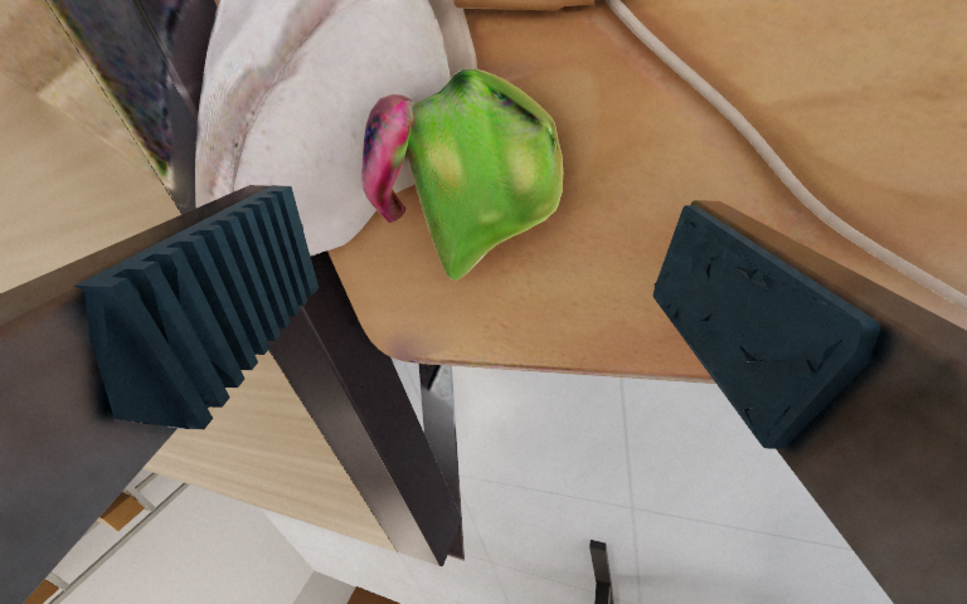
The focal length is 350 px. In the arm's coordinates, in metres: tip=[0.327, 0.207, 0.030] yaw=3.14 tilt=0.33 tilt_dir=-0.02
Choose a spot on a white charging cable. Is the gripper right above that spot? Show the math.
White charging cable: pixel (622, 13)
Spot straight below the gripper: (526, 199)
Offset right in the picture ~ 0.017 m
Offset up in the picture ~ 0.049 m
Picture right, in the arm's axes = (cos(yaw), sin(yaw)) = (cos(3.14), sin(3.14)) = (-1.000, 0.002)
Picture up, in the arm's axes = (-sin(yaw), cos(yaw)) = (-0.002, -1.000)
Move = offset right * picture right + offset up * picture up = 0.017 * (-1.000, 0.002) + 0.049 * (-0.002, -1.000) = (-0.017, -0.049) m
New position = tip + move = (0.327, 0.207) + (-0.017, -0.049) = (0.310, 0.158) m
Length of the move = sqrt((-0.017)**2 + (-0.049)**2) = 0.052 m
Lined up (within 0.02 m)? 0.052 >= 0.02, so no
